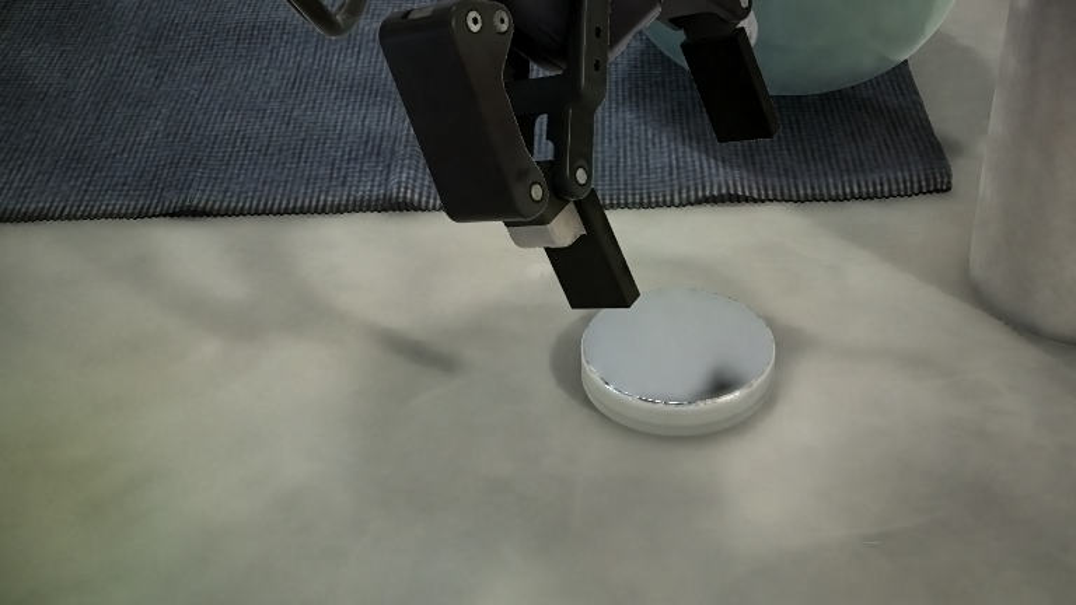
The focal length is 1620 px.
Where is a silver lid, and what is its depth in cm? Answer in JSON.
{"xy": [650, 385], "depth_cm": 51.0}
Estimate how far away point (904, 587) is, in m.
0.455
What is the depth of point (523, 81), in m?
0.447
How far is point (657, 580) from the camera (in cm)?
46.1
